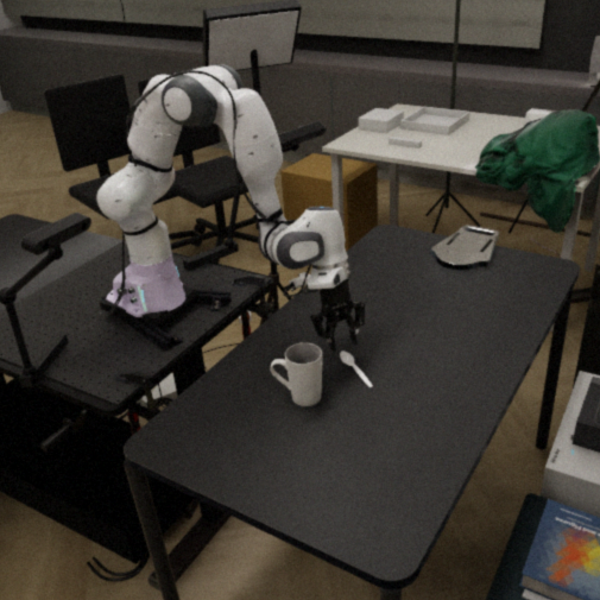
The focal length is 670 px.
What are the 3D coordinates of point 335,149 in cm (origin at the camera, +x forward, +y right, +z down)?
(316.9, 16.9, -71.3)

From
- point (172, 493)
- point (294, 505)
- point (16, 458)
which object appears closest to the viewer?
point (294, 505)

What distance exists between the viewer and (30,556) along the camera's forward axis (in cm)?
215.8

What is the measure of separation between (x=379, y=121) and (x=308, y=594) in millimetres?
2232

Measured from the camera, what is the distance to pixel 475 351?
169.8 centimetres

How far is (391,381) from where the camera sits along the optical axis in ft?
5.293

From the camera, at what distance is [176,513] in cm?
218.8

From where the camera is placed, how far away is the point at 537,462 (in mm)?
2364

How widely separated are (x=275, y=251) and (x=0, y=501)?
1539 mm

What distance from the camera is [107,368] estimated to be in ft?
5.501

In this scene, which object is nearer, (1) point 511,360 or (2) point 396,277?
(1) point 511,360

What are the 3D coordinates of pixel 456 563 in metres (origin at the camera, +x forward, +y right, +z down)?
(2.034, 0.478, 0.803)

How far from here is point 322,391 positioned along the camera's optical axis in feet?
5.246

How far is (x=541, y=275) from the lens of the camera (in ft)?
6.566

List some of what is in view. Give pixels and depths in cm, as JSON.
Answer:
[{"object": "white mug", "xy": [307, 360], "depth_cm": 157.4}, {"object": "green cloth", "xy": [547, 150], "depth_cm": 265.3}, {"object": "metal mounting plate", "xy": [469, 246], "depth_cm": 214.5}, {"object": "blue book", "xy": [567, 556], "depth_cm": 142.9}, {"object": "white tray", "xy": [423, 122], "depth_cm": 328.7}]

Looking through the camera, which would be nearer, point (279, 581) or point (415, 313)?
point (415, 313)

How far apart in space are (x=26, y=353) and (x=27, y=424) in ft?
3.157

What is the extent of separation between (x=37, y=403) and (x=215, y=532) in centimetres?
88.2
